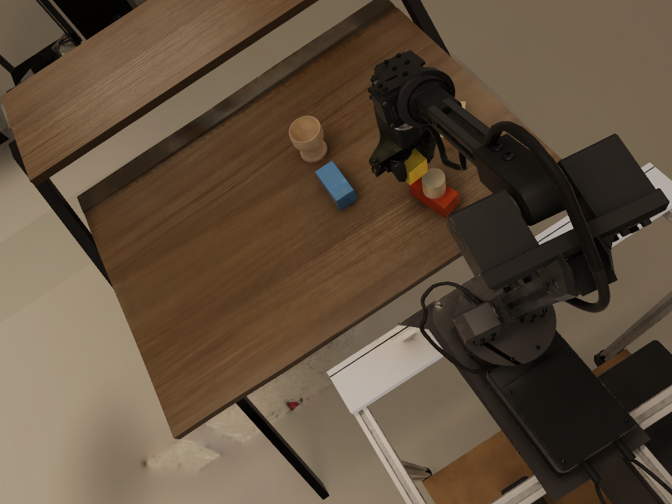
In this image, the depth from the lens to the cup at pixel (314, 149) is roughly 77.1 centimetres.
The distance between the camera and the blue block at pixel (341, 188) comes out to 74.4 centimetres.
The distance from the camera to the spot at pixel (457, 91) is 80.0 centimetres.
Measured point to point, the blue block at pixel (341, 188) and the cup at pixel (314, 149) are 7.8 centimetres apart.
